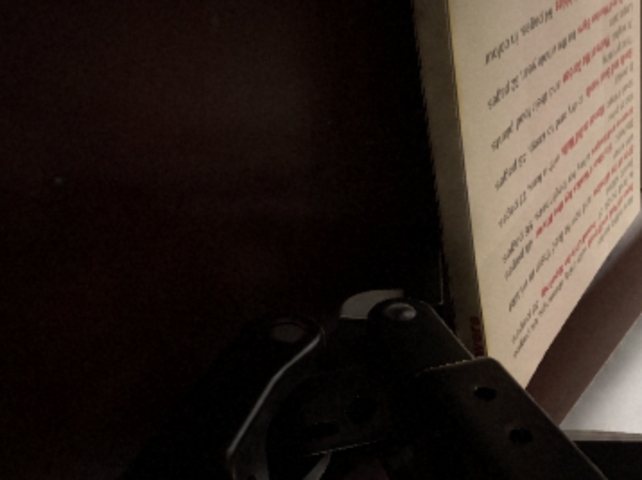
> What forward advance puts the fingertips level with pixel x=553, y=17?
Something like 2.5 cm.
